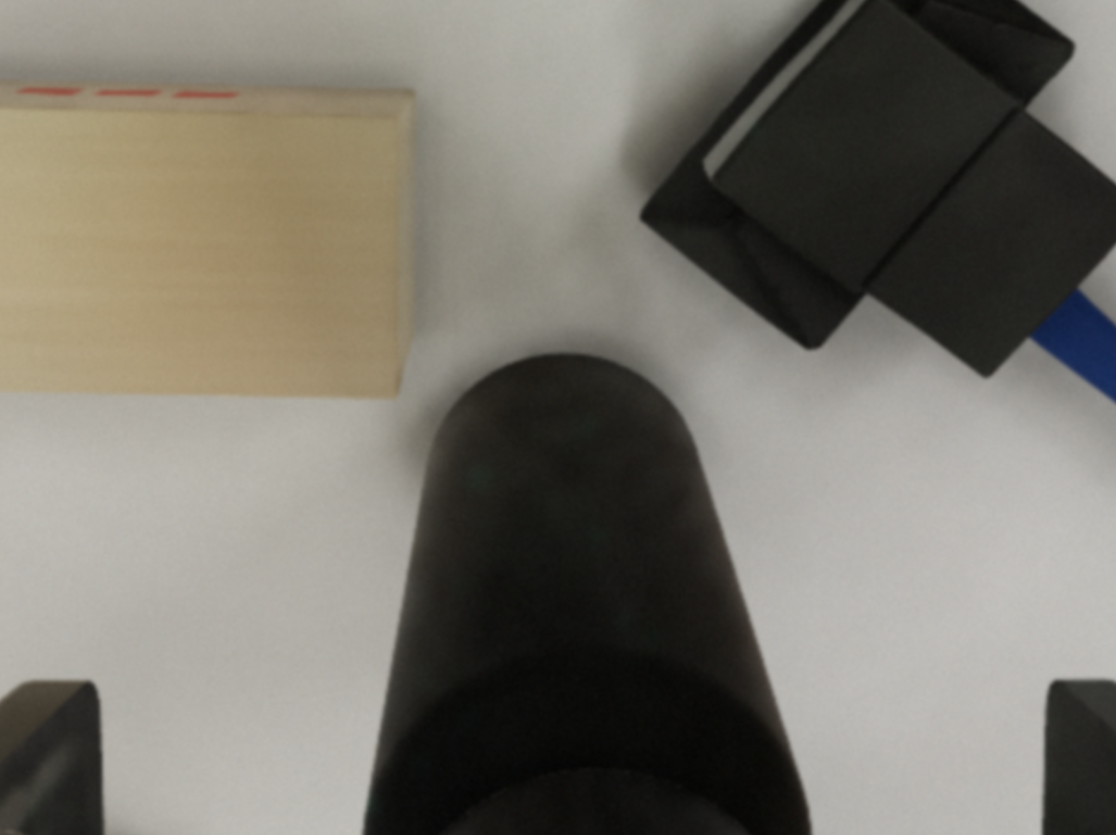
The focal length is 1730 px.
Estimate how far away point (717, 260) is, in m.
0.428
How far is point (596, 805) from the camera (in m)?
0.243
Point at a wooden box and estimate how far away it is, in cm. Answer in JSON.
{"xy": [82, 265], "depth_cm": 39.6}
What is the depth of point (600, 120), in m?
0.451
